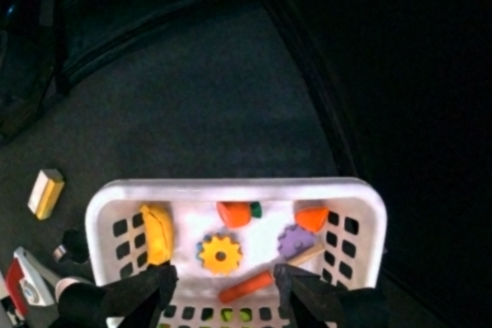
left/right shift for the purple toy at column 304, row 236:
right 9.5 centimetres
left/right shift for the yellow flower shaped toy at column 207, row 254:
left 2.5 centimetres
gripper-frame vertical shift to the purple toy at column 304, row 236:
down 2.6 centimetres
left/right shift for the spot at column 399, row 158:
right 16.3 centimetres
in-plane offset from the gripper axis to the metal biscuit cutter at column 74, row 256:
left 23.2 centimetres / down 6.8 centimetres
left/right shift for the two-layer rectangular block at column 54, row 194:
left 26.1 centimetres
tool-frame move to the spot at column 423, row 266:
right 20.5 centimetres / down 3.5 centimetres / forward 2.6 centimetres
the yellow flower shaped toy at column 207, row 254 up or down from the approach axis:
down
